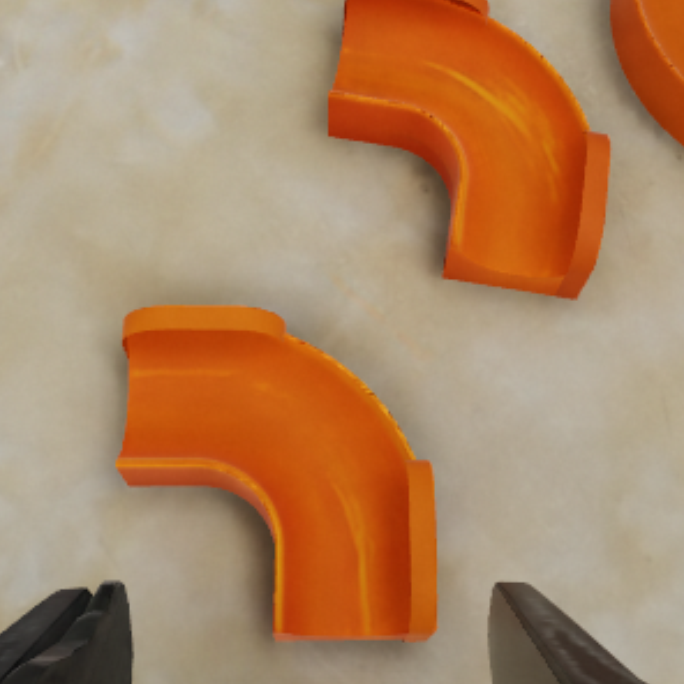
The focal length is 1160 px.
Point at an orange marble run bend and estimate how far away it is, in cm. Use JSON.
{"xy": [303, 421], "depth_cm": 24.6}
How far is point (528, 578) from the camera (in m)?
0.246
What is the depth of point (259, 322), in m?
0.236
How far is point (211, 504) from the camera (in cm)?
24.8
